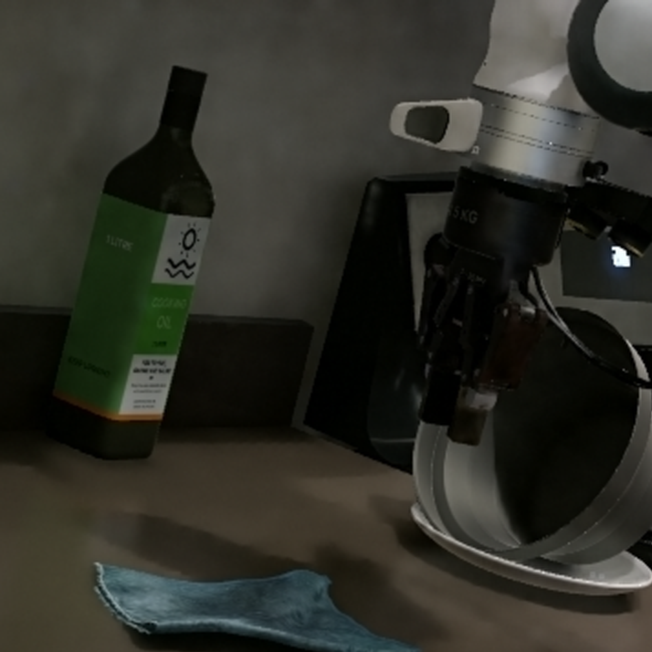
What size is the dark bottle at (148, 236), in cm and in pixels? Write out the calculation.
Real span ~ 30.3 cm
Opposite edges: (93, 456), (184, 94)
Span in the image = sqrt((184 - 93)**2 + (456 - 94)**2) = 373 px
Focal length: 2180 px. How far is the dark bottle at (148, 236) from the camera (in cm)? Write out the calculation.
Depth = focal length * real span / span in the image = 2180 * 30.3 / 373 = 177.1 cm
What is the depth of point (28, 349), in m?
1.796
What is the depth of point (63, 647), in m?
1.287
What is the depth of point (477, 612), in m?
1.604
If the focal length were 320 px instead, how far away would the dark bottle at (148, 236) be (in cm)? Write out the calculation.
Depth = focal length * real span / span in the image = 320 * 30.3 / 373 = 26.0 cm
